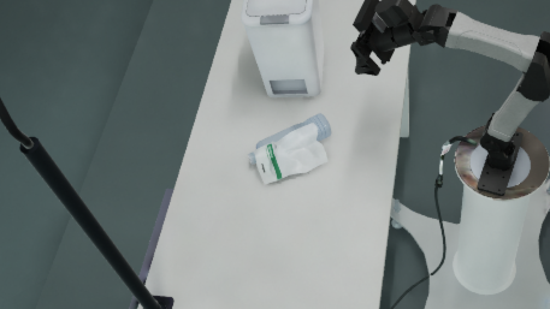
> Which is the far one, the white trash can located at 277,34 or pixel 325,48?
pixel 325,48
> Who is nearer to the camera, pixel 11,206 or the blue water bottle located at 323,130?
the blue water bottle located at 323,130
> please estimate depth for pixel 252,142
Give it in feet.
about 6.9 feet
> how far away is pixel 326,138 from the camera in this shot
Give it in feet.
about 6.8 feet
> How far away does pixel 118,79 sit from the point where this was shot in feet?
about 11.0 feet
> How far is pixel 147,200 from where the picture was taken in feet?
about 9.7 feet
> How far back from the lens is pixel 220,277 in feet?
about 6.2 feet
